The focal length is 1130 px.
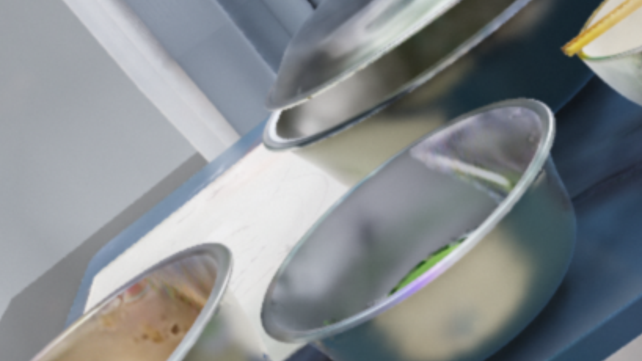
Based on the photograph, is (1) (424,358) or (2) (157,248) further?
(2) (157,248)

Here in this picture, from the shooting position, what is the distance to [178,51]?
288.5cm

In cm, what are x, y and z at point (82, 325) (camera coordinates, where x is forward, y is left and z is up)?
(81.8, 17.4, -10.6)

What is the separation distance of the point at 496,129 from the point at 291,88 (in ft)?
0.47

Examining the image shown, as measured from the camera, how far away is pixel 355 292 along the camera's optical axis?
0.73m

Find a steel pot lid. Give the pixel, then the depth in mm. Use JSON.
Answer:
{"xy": [353, 11], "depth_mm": 715}

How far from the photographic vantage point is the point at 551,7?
2.580ft

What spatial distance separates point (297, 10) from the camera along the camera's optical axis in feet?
9.23

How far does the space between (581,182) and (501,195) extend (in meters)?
0.05

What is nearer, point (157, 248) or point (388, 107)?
point (388, 107)

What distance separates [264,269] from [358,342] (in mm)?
412

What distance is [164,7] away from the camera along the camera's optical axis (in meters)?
2.83

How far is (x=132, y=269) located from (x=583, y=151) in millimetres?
720

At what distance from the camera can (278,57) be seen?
294.8cm

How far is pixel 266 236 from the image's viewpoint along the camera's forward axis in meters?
1.09

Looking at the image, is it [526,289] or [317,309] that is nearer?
[526,289]

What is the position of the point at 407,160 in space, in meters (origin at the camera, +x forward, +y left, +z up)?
(0.748, -0.057, 0.013)

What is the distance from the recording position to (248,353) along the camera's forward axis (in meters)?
0.67
